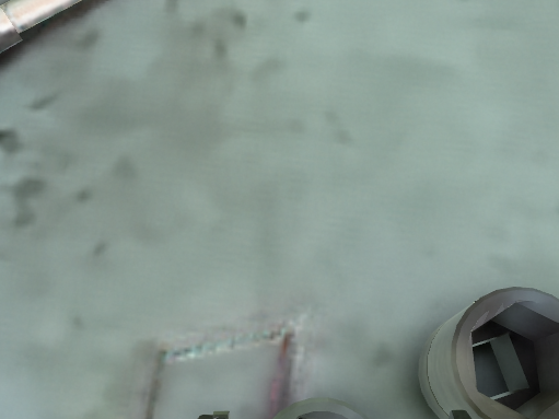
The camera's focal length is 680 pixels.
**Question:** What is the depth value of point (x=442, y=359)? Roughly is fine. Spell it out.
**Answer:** Fourteen centimetres

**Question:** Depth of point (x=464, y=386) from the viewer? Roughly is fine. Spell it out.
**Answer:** Thirteen centimetres

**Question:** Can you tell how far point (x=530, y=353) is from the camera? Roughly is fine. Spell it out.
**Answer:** Fifteen centimetres

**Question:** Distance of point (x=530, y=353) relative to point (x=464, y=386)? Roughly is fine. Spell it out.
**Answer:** Three centimetres

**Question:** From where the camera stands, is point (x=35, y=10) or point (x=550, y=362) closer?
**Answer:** Point (x=550, y=362)

